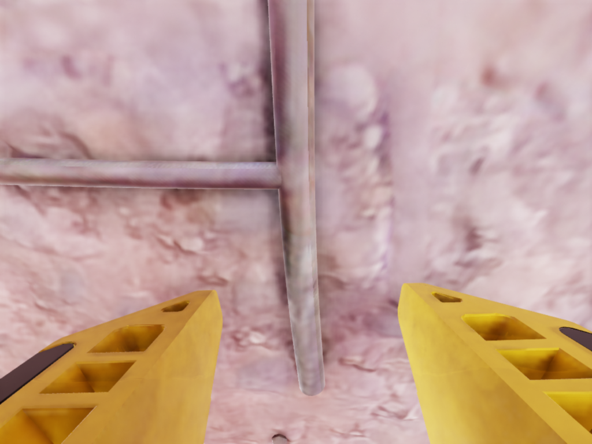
Input: how far away is the surface at (130,126) from the camera in this shot
a) 4.2 cm
b) 38.2 cm
c) 8.8 cm
d) 18.3 cm
Output: c
Input: how far away is the surface at (161,383) from the camera in this shot
a) 5.8 cm
b) 21.6 cm
c) 9.0 cm
d) 13.9 cm
Output: a
Input: how far away is the surface at (515,191) from the camera in this shot
a) 9.6 cm
b) 4.7 cm
Output: a
Input: how far away is the surface at (570,40) from the camera in this shot
a) 8.0 cm
b) 12.0 cm
c) 17.9 cm
Output: a
